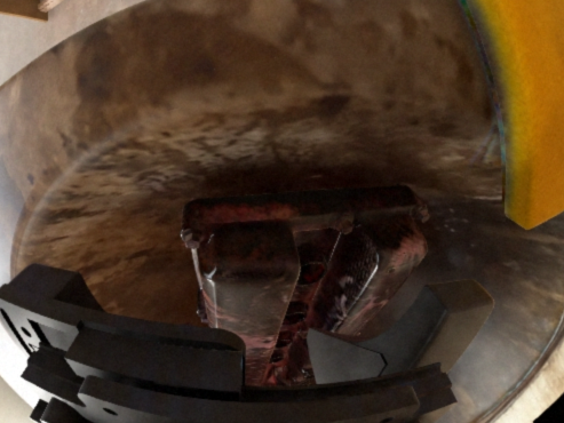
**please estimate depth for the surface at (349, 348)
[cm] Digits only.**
8.9

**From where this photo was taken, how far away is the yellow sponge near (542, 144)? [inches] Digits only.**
2.4

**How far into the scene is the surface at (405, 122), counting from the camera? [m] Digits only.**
0.108

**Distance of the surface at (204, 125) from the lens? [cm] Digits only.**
10.2

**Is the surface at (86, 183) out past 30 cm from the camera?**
No

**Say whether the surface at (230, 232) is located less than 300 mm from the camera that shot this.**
Yes

